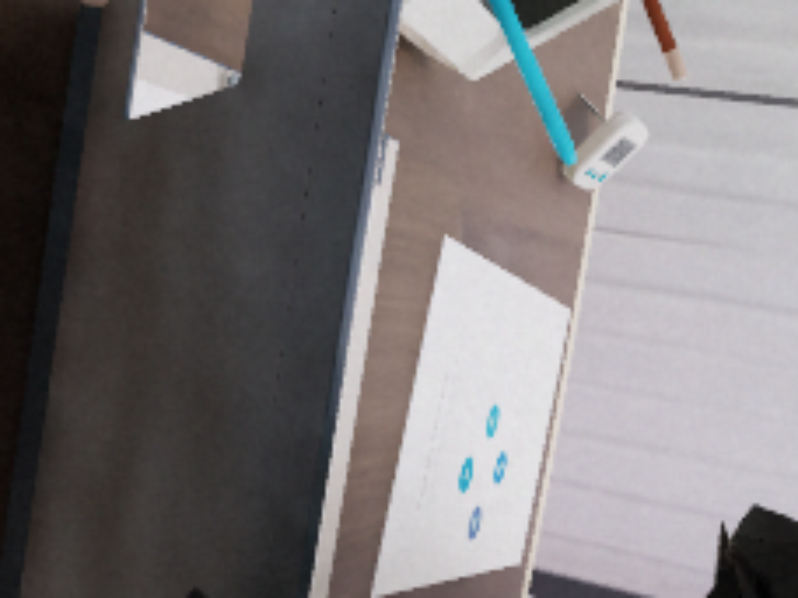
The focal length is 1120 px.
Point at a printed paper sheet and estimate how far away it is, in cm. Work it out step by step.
Location: (463, 466)
Endpoints: (445, 580), (506, 273)
Apparent size = sqrt((506 - 445)^2 + (580 - 273)^2) = 313 px
Real size ≈ 20.9 cm
Distance from the camera = focal length * real size / apparent size = 1120 * 20.9 / 313 = 74.8 cm
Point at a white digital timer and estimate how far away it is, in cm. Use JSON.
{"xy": [617, 127], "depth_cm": 79.9}
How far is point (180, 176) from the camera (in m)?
0.216
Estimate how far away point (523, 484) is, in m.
0.876
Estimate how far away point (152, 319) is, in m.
0.223
